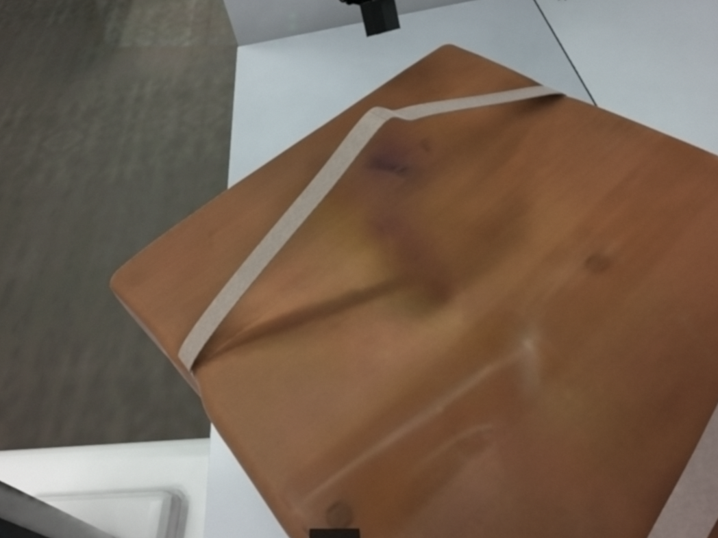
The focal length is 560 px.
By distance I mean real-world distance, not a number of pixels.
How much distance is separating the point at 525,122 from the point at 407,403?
194 mm

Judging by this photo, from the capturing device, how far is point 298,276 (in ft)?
0.96

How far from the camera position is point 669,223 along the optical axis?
11.14 inches

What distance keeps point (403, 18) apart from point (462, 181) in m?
0.48

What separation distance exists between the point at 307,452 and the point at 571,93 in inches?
19.71

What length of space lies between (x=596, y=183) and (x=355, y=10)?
51.9 cm

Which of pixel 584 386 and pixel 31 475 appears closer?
pixel 584 386

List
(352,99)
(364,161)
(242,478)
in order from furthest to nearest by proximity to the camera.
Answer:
1. (352,99)
2. (242,478)
3. (364,161)

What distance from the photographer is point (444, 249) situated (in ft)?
0.96

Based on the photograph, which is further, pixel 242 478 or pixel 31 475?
pixel 31 475

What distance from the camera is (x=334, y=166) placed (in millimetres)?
253

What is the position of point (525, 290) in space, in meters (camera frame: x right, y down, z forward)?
(0.080, 0.010, 0.273)

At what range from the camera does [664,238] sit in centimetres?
27.9

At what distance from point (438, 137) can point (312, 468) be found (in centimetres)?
20.8

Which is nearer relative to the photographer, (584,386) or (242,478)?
(584,386)

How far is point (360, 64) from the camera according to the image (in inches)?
26.48

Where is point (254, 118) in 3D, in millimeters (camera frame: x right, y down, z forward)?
(-120, -171, 636)

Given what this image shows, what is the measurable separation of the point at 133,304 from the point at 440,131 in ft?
0.67

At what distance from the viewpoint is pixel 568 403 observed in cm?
23.5

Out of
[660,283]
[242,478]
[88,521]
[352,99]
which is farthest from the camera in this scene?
[88,521]

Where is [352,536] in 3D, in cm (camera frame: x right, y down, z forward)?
(-0.2, 7.8, 16.0)

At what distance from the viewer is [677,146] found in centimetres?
30.7

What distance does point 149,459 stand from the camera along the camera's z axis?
87.7 centimetres
